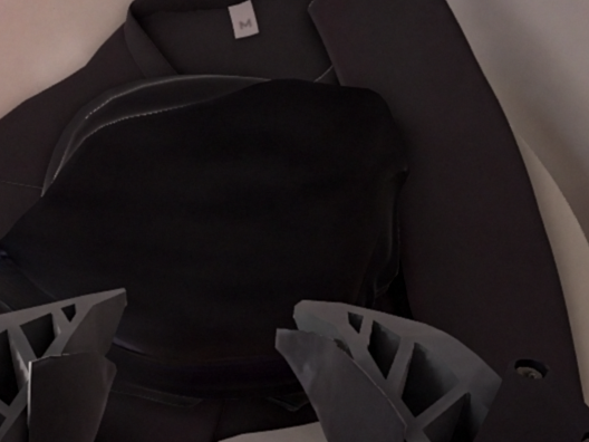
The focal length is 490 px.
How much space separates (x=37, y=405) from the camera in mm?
58

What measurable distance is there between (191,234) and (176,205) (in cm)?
1.5

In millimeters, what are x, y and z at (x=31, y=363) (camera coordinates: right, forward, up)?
(-35, 57, -20)

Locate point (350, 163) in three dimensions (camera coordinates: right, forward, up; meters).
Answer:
(0.030, 0.251, 0.029)

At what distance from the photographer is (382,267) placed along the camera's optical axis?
25.8cm

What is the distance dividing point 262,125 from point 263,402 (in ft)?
0.533

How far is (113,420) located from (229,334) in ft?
0.383

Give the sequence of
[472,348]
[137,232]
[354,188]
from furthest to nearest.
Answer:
[472,348], [354,188], [137,232]

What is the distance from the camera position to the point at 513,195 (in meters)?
0.315

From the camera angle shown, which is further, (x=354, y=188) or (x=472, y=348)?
(x=472, y=348)

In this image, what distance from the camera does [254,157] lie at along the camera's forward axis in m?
0.225

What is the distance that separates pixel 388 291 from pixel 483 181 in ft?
0.320

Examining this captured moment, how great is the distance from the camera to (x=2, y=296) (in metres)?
0.213

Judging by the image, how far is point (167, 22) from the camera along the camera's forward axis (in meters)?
0.296

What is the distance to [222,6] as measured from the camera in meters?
0.304

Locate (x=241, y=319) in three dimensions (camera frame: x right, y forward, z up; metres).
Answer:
(-0.022, 0.208, -0.043)

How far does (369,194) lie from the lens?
0.255 metres

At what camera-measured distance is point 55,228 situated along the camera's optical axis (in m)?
0.195

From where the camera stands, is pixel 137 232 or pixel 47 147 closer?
pixel 137 232

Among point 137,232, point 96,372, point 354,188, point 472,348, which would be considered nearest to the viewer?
point 96,372

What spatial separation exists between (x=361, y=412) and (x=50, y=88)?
283mm

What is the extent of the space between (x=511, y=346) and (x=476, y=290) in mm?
50
